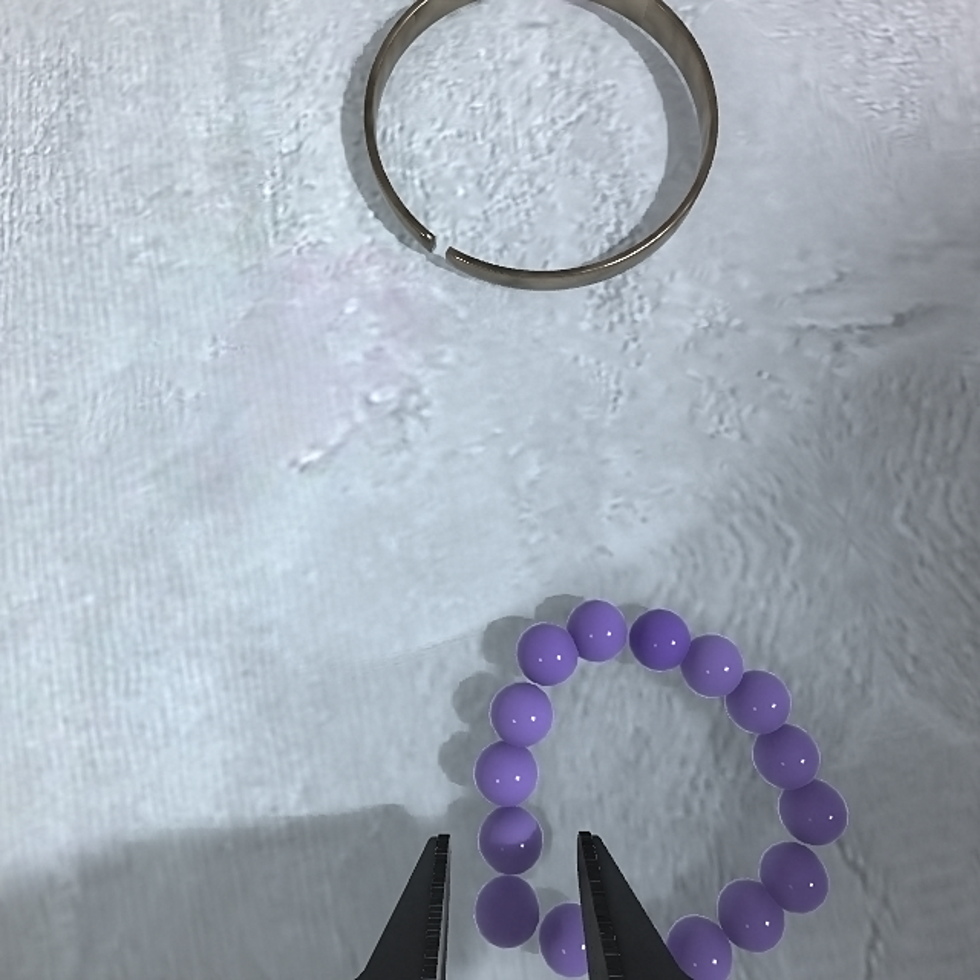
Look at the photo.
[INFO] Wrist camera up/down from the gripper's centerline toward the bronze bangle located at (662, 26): up
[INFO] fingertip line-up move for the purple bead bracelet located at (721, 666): 32 mm to the right, then 25 mm up
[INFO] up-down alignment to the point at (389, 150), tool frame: 104 mm up
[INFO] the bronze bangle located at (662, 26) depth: 143 mm
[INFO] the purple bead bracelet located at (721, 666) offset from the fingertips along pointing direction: 9 mm
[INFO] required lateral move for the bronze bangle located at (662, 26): right
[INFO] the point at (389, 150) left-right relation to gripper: left
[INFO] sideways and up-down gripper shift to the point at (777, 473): 47 mm to the right, then 49 mm up
